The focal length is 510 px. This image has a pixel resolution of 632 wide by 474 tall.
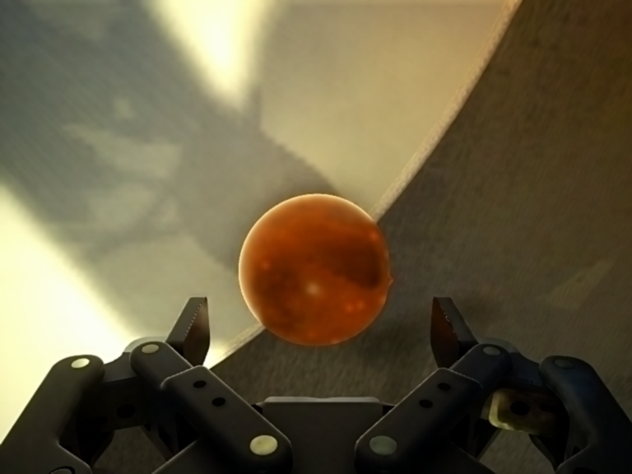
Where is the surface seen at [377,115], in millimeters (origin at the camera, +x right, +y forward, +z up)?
(31, 254, 61)

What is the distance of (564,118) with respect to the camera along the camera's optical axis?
50.95 inches

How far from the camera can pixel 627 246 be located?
1405mm

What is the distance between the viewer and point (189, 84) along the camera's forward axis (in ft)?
0.819

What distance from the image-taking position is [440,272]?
1434 mm

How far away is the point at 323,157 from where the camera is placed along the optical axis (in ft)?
0.857

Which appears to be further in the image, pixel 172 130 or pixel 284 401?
pixel 172 130

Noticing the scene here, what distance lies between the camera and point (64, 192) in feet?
0.877

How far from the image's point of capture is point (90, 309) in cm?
29.0

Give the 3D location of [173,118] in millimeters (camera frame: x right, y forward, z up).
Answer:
(-72, 255, 59)

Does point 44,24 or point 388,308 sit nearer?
point 44,24

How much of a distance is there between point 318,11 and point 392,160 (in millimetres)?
80

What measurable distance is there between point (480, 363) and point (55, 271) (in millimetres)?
237

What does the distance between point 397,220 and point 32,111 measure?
118.9 centimetres

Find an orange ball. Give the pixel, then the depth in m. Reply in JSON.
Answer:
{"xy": [286, 268], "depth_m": 0.209}

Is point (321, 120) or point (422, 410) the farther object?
point (321, 120)

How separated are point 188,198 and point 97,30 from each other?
0.297ft

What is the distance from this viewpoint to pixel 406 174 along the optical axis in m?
0.264
